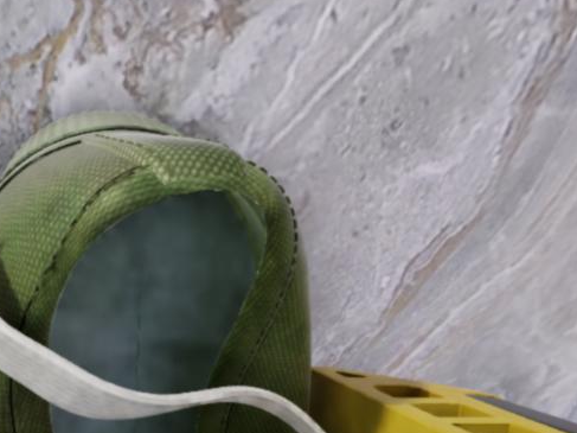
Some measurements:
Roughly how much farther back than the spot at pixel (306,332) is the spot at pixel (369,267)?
About 0.063 m
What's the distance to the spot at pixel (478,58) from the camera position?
About 0.149 m
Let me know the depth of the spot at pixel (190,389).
About 0.127 m
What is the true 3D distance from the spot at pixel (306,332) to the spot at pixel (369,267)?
About 0.066 m
